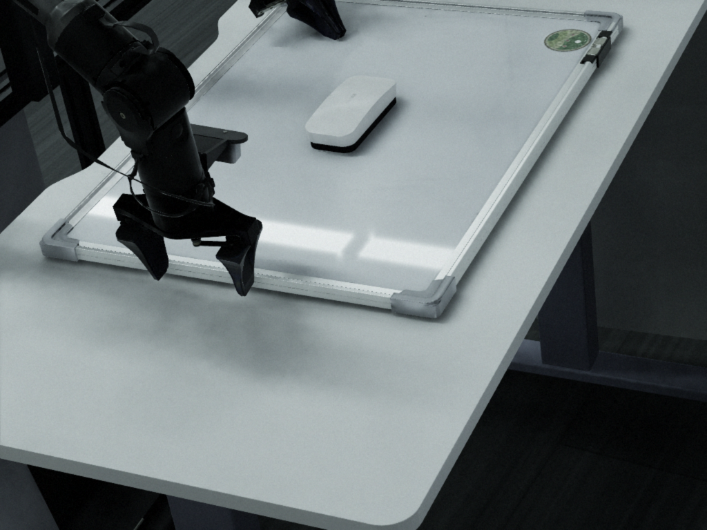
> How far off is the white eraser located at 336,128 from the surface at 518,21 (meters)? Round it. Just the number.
0.3
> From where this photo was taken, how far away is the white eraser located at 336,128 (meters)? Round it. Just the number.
1.8
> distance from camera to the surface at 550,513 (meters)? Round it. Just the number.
2.4
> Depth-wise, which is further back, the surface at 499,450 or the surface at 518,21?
surface at 499,450
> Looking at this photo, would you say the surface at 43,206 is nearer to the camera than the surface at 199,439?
no
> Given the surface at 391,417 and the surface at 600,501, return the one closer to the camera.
surface at 391,417
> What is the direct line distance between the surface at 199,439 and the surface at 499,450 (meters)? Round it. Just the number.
1.1
